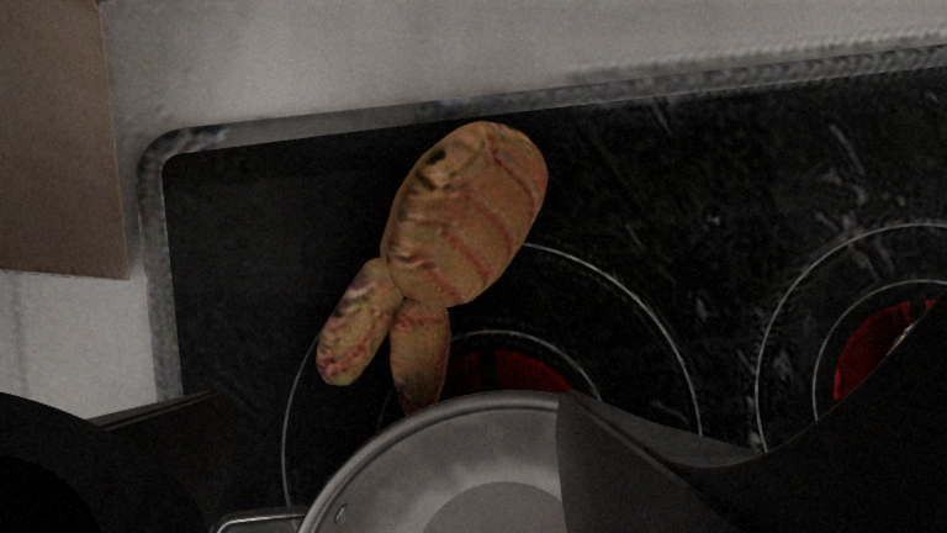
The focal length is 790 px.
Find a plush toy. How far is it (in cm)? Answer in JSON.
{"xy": [480, 217], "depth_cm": 18.4}
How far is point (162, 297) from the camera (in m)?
0.199
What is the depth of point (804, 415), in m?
0.203
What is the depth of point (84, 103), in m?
0.189
